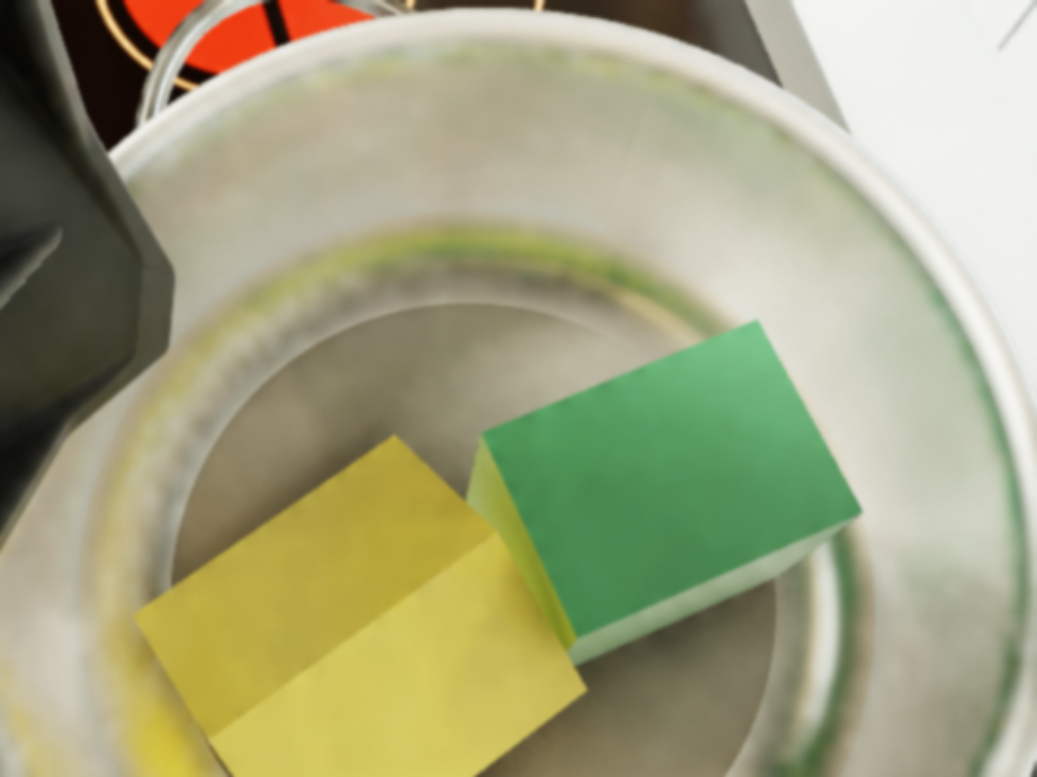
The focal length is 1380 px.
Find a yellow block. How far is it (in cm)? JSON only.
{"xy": [432, 639], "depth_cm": 16.0}
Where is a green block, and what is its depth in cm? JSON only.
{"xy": [730, 507], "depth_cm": 16.2}
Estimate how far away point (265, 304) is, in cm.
20.9
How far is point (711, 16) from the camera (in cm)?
25.6
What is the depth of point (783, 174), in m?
0.172
